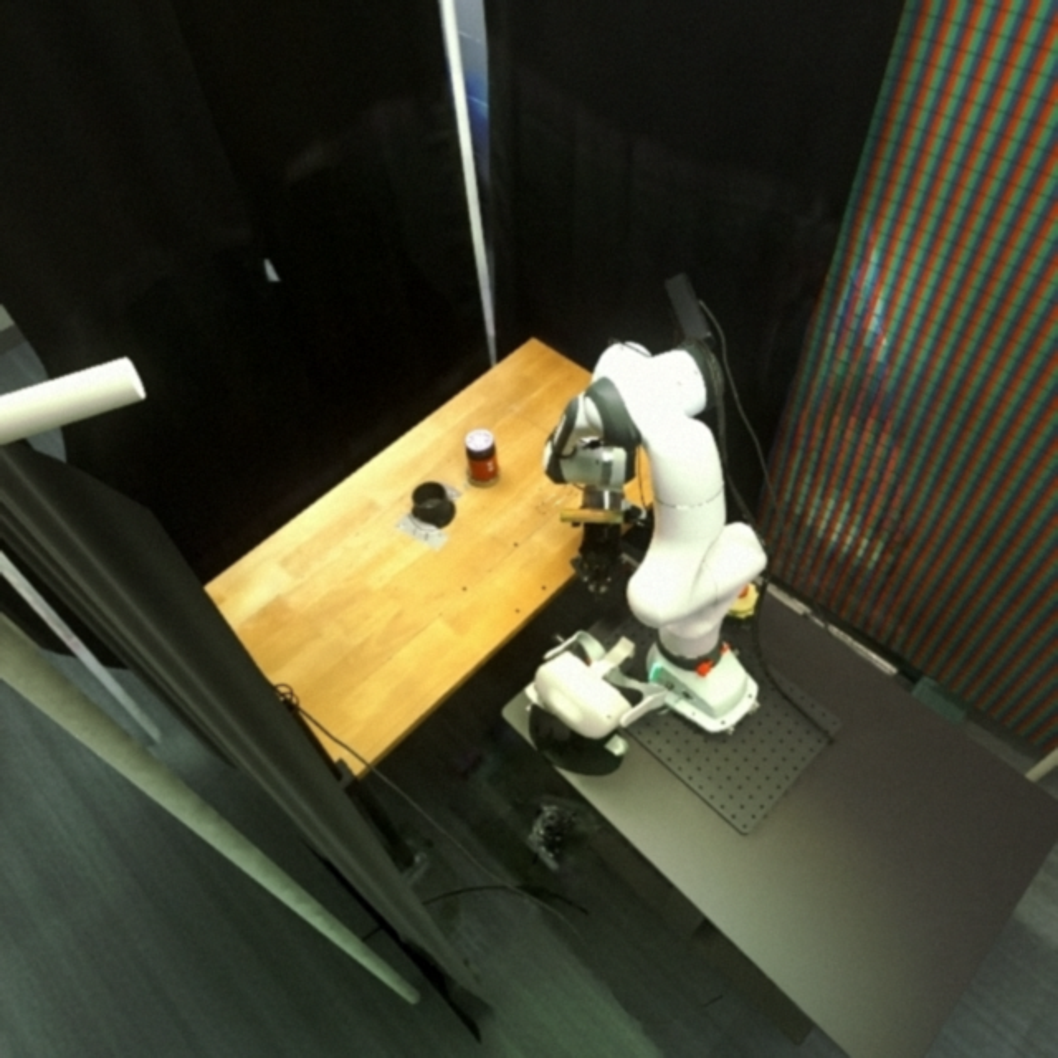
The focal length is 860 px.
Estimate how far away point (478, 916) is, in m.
2.290
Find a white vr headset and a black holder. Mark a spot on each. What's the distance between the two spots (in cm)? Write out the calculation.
White vr headset: at (589, 706), depth ≈ 147.8 cm
Black holder: at (420, 501), depth ≈ 200.9 cm
Difference in the image plane ≈ 51.6 cm
Depth difference = 200.9 - 147.8 = 53.1 cm
Total distance = √(difference in the image plane² + depth difference²) = √(51.6² + 53.1²) = 74.0 cm
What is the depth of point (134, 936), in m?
2.307
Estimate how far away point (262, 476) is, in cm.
222.5
